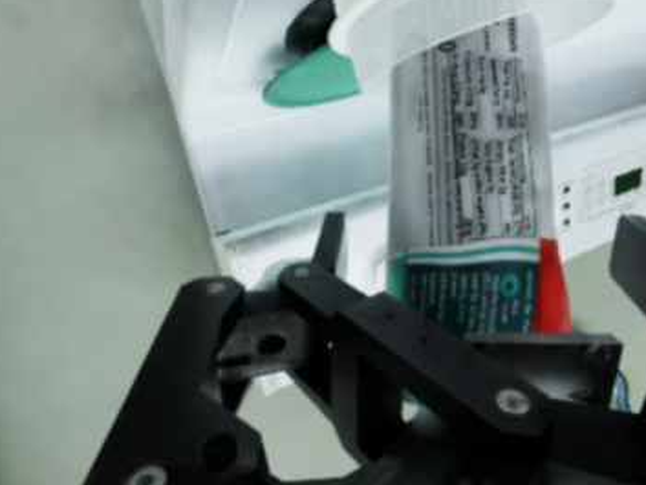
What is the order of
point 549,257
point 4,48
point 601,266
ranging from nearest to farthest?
1. point 549,257
2. point 4,48
3. point 601,266

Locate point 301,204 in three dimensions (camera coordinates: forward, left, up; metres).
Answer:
(0.446, 0.017, 0.037)

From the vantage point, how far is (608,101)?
1.788 ft

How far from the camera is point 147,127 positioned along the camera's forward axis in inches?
20.09

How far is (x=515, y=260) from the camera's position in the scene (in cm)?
12.2

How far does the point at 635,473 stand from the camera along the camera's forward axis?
2.65 inches

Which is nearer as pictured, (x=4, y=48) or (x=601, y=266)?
(x=4, y=48)

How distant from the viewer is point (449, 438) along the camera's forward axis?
75 millimetres

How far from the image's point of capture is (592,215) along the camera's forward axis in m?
0.502

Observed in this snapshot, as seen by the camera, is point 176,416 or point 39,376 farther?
point 39,376

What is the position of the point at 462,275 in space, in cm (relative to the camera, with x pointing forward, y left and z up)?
(12.3, -3.6, -0.8)

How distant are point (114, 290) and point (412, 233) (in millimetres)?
437

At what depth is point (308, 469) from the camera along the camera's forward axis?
56.1 cm

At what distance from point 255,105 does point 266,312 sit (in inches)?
12.96

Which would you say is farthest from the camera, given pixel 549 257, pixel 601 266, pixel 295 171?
pixel 601 266

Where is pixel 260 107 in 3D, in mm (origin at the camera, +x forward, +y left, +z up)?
(415, 51, 117)

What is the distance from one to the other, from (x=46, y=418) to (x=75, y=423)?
2.5 centimetres

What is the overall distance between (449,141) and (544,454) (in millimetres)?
79

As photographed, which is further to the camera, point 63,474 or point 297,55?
point 63,474

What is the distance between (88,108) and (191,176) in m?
0.115

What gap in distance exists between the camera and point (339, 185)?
45.5cm

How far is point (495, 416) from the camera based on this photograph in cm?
6.8

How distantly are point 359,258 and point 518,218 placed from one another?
289 mm
